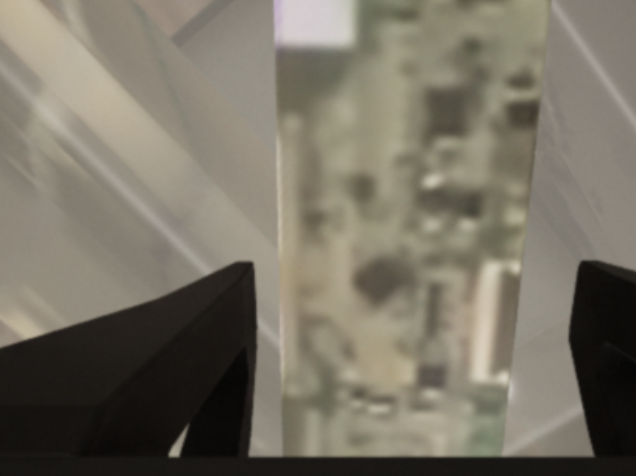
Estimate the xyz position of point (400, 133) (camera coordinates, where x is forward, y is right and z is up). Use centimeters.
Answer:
(12.6, 1.2, 1.5)

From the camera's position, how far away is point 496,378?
14.5 cm

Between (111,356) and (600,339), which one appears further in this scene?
(600,339)

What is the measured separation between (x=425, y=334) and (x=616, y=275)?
0.04 meters

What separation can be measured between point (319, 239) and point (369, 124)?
0.02m

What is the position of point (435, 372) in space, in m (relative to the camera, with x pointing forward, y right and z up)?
(0.145, 0.019, -0.022)

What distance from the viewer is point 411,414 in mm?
149

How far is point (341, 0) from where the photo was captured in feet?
0.39

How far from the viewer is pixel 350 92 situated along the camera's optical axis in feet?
0.40

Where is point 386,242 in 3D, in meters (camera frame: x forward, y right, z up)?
(0.134, 0.010, -0.001)

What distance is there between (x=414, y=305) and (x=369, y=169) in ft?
0.08

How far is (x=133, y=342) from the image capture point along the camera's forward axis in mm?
77

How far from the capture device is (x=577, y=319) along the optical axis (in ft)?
0.43

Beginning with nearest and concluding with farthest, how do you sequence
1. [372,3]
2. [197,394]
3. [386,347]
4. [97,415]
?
[97,415] < [197,394] < [372,3] < [386,347]

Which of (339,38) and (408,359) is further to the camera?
(408,359)

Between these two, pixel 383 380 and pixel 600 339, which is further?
pixel 383 380

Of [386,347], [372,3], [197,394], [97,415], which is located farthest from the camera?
[386,347]

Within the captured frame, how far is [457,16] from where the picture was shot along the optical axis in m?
0.12

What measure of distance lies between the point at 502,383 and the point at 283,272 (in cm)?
4.1

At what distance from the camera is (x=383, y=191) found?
0.13 metres

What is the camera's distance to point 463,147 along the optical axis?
127 mm

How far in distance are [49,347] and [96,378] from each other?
1.2 cm

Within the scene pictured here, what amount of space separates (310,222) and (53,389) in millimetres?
73
